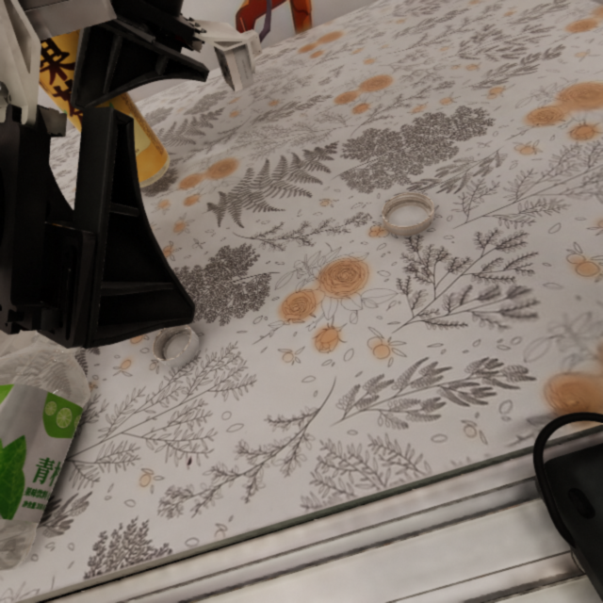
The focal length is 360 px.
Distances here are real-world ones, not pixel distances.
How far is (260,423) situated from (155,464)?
0.241ft

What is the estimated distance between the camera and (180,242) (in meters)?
0.368

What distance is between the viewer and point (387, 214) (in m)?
0.308

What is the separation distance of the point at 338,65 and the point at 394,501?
21.22 inches

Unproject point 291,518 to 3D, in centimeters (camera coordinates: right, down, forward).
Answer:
(-0.5, 11.7, 19.6)

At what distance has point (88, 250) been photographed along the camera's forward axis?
14.8cm

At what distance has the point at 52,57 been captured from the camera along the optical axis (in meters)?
0.301

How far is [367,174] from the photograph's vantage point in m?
0.349

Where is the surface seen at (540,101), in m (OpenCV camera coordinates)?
(0.224, -0.188, 0.342)

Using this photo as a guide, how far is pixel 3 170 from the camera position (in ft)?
0.467

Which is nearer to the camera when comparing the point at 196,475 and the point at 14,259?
the point at 14,259

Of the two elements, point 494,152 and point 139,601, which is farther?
point 494,152

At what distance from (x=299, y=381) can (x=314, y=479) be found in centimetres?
6.1

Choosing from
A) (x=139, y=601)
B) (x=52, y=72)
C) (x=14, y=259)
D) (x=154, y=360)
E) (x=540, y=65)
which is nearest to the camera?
(x=14, y=259)

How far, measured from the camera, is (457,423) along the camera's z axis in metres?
0.200

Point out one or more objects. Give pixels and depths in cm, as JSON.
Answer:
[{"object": "white bottle cap", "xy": [180, 338], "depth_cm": 29.1}]

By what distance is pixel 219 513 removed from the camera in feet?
0.680

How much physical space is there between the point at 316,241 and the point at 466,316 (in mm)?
137
